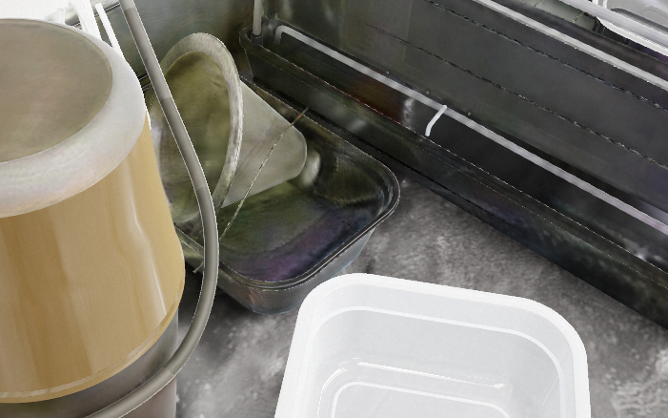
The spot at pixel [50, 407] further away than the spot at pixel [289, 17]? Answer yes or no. no
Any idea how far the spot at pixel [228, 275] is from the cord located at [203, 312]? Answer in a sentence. My estimate is 8.6 centimetres.
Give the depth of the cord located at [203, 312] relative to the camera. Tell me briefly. About 35.4 centimetres.
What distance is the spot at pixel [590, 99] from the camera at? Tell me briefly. About 44.7 centimetres from the camera.
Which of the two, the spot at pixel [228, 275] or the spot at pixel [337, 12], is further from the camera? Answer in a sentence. The spot at pixel [337, 12] sits farther back.
